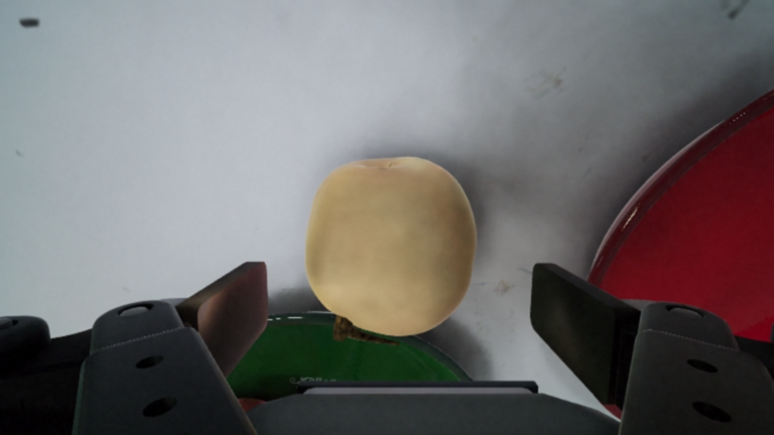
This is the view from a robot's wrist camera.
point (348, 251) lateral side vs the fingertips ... Left.
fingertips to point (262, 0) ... 13 centimetres.
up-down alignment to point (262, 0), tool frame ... Up: 11 centimetres.
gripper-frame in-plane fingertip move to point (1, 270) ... Left: 24 centimetres, down: 2 centimetres.
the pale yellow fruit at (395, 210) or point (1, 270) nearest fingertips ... The pale yellow fruit at (395, 210).
